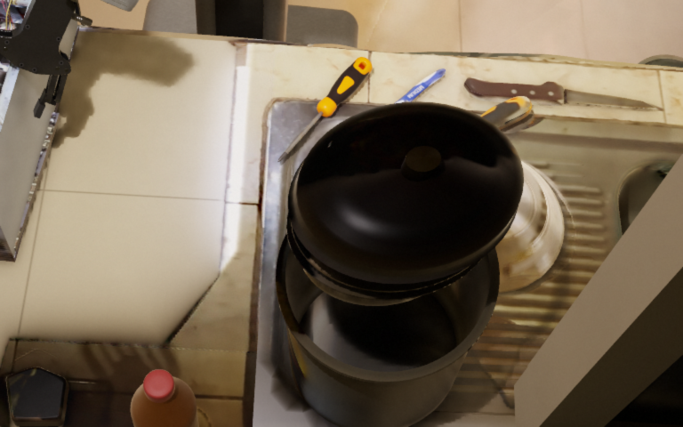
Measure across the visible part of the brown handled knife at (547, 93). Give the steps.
True size ≈ 22.6 cm
Edges: (463, 89), (621, 97)
Size in pixels = √((621 - 463)² + (97 - 89)²) = 158 px
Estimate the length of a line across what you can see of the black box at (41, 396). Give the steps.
True size ≈ 6.4 cm
Edges: (8, 396), (67, 396)
Size in pixels = 67 - 8 = 59 px
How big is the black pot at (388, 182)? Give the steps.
True size ≈ 23.7 cm
Edges: (288, 240), (520, 159)
Size in pixels = √((520 - 288)² + (240 - 159)²) = 246 px
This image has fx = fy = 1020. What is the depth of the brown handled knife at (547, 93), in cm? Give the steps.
Depth = focal length × true size / size in pixels = 1020 × 22.6 / 158 = 145.9 cm
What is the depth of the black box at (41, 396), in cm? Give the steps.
Depth = focal length × true size / size in pixels = 1020 × 6.4 / 59 = 110.6 cm
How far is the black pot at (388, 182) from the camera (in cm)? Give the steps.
Depth = focal length × true size / size in pixels = 1020 × 23.7 / 246 = 98.3 cm
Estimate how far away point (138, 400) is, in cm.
103.4
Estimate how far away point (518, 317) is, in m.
1.289
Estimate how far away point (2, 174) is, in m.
1.157
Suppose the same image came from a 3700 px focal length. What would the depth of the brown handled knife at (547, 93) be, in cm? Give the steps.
Depth = focal length × true size / size in pixels = 3700 × 22.6 / 158 = 529.2 cm
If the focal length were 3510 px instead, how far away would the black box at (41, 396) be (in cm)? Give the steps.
Depth = focal length × true size / size in pixels = 3510 × 6.4 / 59 = 380.7 cm
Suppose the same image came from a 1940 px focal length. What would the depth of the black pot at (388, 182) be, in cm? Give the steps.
Depth = focal length × true size / size in pixels = 1940 × 23.7 / 246 = 186.9 cm
